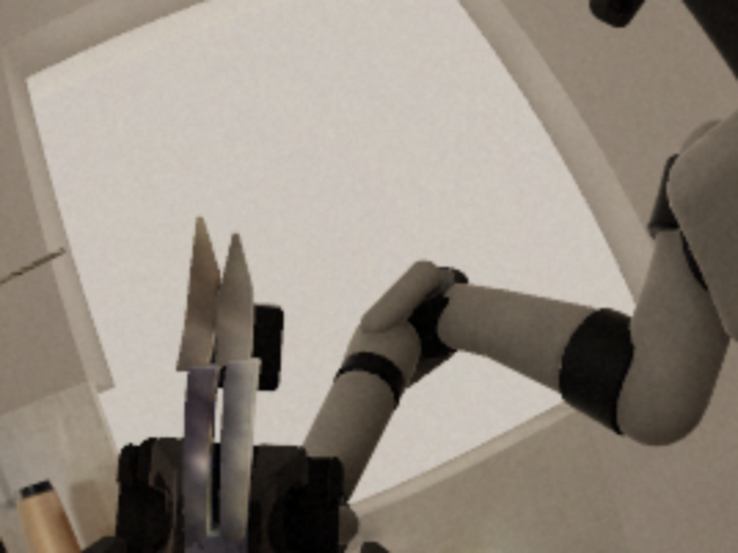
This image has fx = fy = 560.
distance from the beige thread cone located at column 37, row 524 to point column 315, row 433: 405 millimetres.
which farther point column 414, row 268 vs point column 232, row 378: Point column 414, row 268.
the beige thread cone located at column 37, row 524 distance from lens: 540 millimetres.
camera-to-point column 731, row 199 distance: 267 millimetres.
